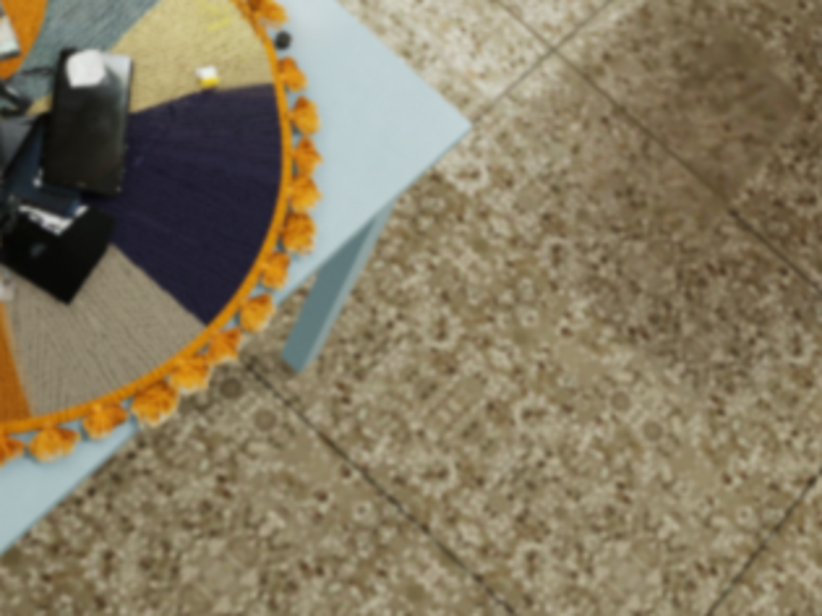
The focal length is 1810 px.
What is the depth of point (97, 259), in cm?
165.5
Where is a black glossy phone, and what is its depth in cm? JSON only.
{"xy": [79, 100], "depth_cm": 171.3}
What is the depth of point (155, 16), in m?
1.792
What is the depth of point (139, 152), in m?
1.722
